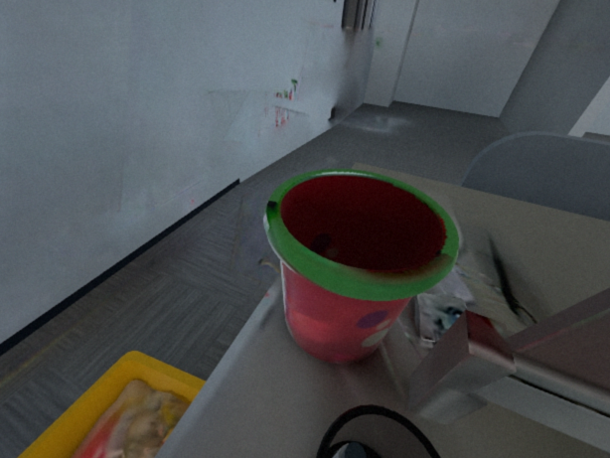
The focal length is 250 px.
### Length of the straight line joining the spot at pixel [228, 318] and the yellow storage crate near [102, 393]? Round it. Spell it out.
Twenty inches.

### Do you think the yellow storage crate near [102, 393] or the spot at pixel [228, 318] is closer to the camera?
The yellow storage crate near [102, 393].

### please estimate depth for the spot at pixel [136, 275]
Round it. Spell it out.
Fifty-one inches.

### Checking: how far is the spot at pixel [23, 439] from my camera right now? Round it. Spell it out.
Thirty-one inches.

